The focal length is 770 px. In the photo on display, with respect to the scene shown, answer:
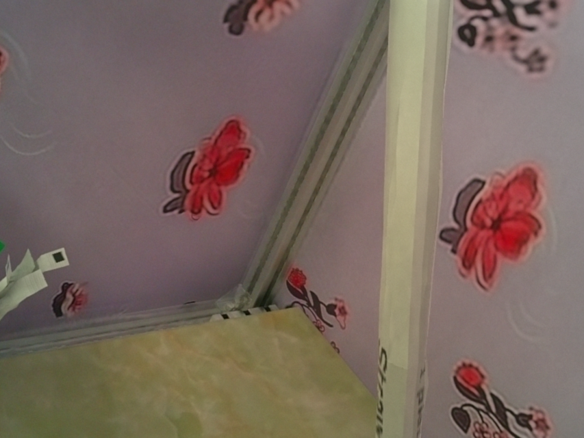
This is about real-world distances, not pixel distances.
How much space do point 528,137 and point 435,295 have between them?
0.17 metres

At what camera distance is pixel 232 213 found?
0.82 metres

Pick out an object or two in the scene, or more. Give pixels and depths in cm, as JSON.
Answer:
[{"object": "wrapped straw", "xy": [406, 345], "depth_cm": 12.1}]

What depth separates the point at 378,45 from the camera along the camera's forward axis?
0.73 meters

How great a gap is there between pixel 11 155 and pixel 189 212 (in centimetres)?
20.5

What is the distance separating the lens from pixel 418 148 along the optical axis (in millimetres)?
105

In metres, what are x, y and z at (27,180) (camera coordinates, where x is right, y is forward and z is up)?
(-0.222, 0.647, 0.032)

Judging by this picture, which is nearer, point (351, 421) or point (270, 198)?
point (351, 421)

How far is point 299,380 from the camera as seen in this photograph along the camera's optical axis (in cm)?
77.0

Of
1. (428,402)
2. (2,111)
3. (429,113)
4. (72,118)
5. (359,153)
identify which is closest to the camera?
(429,113)

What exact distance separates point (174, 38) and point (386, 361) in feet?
1.83

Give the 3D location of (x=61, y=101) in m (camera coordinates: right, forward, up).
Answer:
(-0.185, 0.619, 0.094)

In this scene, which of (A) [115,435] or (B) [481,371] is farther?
(B) [481,371]

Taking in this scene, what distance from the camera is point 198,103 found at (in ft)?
2.30

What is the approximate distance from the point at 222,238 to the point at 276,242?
61 mm

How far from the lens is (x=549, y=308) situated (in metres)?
0.64

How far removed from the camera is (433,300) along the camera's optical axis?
732 mm

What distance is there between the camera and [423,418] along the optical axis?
0.74 m
